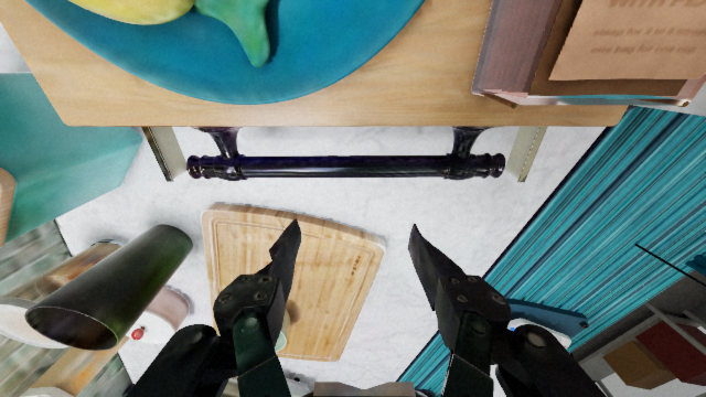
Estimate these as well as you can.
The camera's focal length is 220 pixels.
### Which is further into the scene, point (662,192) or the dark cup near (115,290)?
Point (662,192)

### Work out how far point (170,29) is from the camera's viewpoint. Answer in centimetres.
Approx. 13.0 cm

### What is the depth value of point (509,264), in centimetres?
Approx. 43.1 cm

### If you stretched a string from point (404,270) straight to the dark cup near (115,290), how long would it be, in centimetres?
Approx. 41.7 cm

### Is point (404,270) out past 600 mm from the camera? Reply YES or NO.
NO

